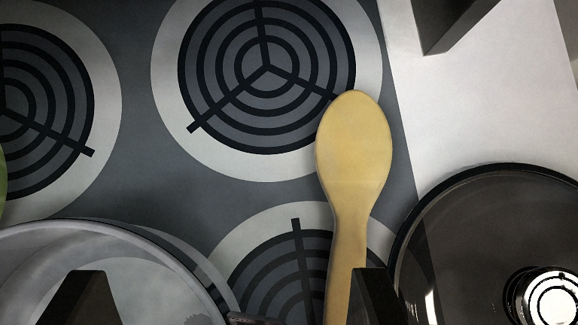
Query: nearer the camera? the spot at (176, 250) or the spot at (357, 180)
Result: the spot at (176, 250)
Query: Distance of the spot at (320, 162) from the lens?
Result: 193 mm
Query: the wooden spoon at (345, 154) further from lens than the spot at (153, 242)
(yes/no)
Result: yes
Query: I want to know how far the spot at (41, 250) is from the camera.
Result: 184 mm
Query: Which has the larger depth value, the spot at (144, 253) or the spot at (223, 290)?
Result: the spot at (144, 253)
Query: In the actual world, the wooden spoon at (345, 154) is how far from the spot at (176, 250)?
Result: 89 mm
